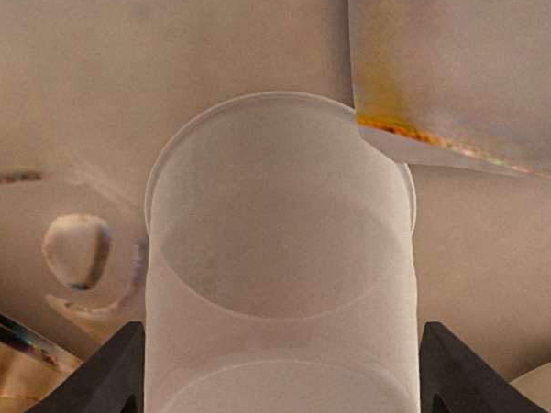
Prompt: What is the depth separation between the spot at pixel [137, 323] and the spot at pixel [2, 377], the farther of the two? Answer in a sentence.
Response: Behind the spot at pixel [137, 323], at a greater camera distance, sits the spot at pixel [2, 377], by 5.3 centimetres.

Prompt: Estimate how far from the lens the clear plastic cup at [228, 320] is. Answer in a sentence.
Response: The camera is separated from the clear plastic cup at [228, 320] by 9.0 centimetres.

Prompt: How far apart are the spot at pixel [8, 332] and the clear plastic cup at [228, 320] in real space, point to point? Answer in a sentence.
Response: The Euclidean distance from the spot at pixel [8, 332] to the clear plastic cup at [228, 320] measures 10.0 centimetres.

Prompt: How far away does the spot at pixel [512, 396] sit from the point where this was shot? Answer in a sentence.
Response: The spot at pixel [512, 396] is at a depth of 8.0 centimetres.

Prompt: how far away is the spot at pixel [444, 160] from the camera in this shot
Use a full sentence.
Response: The distance between the camera and the spot at pixel [444, 160] comes out to 13.1 centimetres.

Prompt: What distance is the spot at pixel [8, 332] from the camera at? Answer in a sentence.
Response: Looking through the camera, the spot at pixel [8, 332] is about 15.7 centimetres away.

